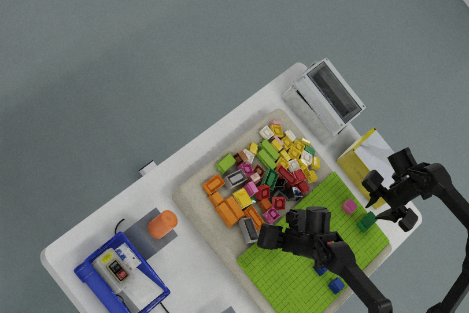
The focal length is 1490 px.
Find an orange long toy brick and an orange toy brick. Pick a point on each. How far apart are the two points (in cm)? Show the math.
Orange long toy brick: at (231, 217), depth ≈ 384.0 cm
Orange toy brick: at (237, 213), depth ≈ 386.1 cm
Difference across the image ≈ 1.8 cm
Depth difference = 386.1 - 384.0 = 2.1 cm
Distance = sqrt(difference across the image^2 + depth difference^2) = sqrt(1.8^2 + 2.1^2) = 2.8 cm
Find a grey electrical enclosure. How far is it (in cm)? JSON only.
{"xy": [311, 120], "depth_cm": 426.4}
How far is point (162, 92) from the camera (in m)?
5.06
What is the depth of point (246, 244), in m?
3.85
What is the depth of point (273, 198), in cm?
395.0
